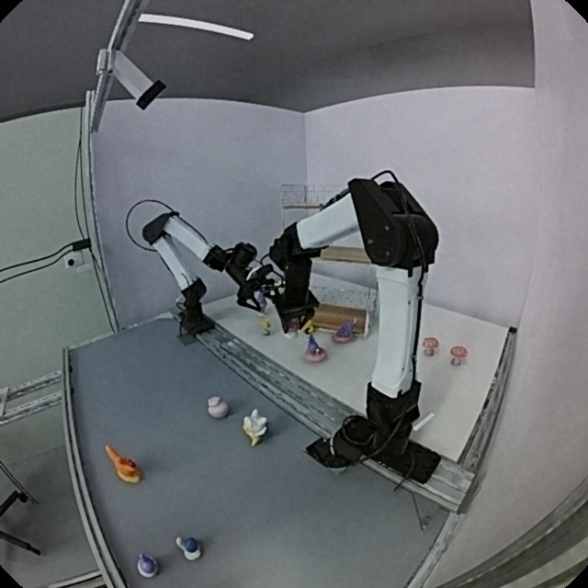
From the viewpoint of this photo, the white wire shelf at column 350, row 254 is 88 cm away.
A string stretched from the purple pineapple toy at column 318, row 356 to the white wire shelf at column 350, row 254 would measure 35 cm.
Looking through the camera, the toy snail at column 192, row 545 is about 27 cm away.
